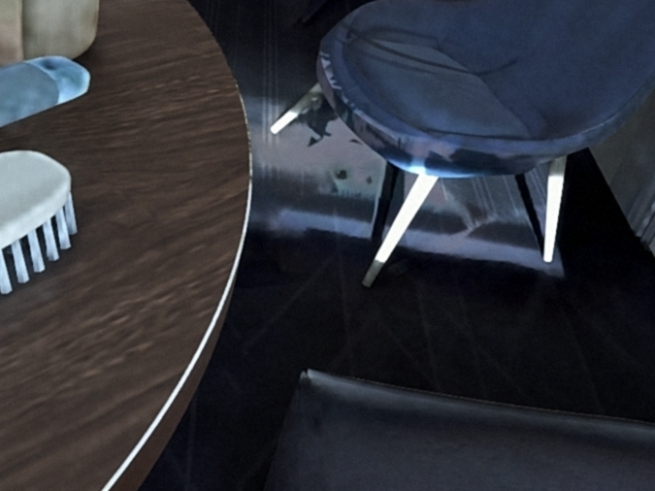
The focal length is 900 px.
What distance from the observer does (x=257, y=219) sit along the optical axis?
6.914ft

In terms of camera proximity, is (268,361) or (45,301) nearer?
(45,301)

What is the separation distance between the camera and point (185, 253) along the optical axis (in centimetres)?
33.8

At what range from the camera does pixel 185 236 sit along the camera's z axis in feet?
1.135

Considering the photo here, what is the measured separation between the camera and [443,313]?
199.6cm

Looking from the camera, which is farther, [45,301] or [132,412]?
[45,301]

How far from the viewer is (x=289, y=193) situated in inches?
87.56

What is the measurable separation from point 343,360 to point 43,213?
5.009 feet

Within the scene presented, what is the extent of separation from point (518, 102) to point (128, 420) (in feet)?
6.730

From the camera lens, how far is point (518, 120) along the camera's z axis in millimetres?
2151

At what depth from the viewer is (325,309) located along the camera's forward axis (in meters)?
1.915

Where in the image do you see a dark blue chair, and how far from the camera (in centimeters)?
(584, 65), 210.8 centimeters

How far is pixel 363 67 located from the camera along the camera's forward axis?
215.3 centimetres

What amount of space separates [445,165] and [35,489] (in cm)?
171.1

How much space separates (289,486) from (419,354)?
727 millimetres

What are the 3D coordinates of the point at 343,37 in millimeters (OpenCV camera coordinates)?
(40, -509, 2196)

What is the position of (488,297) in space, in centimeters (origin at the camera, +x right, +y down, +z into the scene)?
(37.2, 12.0, 208.2)

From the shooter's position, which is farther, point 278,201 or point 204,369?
point 278,201
